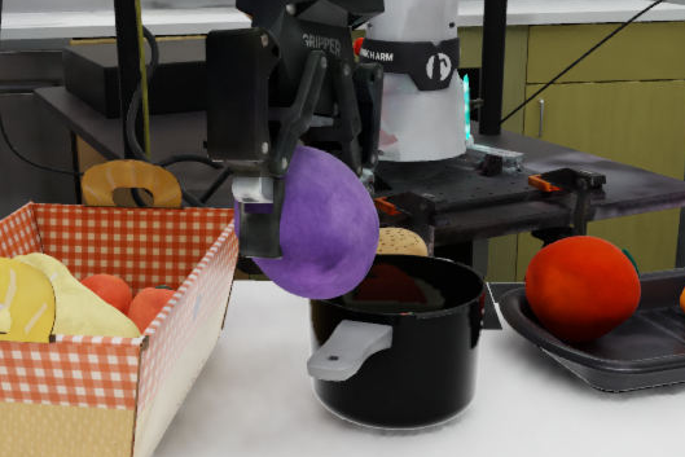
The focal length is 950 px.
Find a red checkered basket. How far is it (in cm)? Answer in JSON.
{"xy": [58, 390], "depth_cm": 50.3}
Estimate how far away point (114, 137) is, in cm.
148.8
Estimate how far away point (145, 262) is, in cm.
73.9
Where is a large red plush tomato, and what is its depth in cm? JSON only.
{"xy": [601, 293], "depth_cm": 65.4}
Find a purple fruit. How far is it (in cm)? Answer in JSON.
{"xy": [316, 223], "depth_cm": 44.3}
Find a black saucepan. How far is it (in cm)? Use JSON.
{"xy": [346, 364], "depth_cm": 50.5}
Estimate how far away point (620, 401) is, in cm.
61.9
